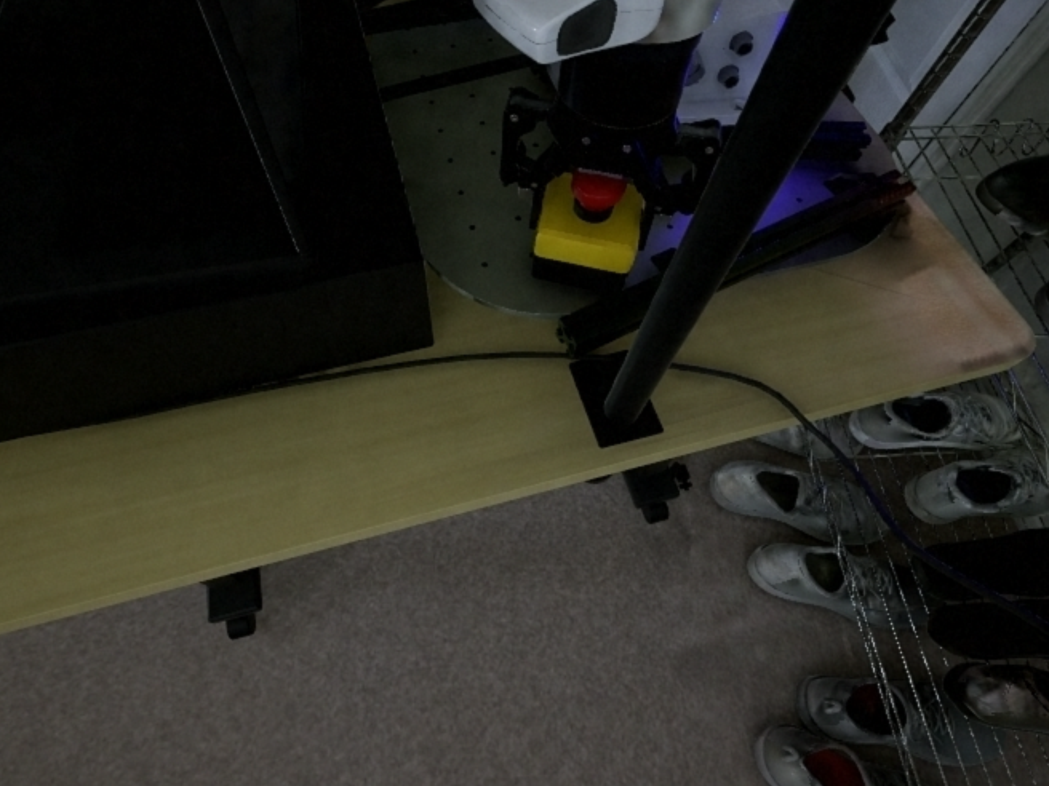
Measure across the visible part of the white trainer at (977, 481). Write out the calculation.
Physical span ≈ 8.7 cm
Opposite edges: (973, 460), (984, 515)
Span in the image = √((984 - 973)² + (515 - 460)²) = 56 px
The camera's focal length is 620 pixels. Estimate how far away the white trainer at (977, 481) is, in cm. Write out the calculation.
Depth = focal length · physical span / span in the image = 620 · 8.7 / 56 = 96.3 cm
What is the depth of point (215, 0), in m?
0.225
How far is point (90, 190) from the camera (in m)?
0.381
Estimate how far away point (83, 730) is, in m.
0.993
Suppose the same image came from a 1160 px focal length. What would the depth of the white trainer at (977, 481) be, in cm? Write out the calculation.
Depth = focal length · physical span / span in the image = 1160 · 8.7 / 56 = 180.2 cm
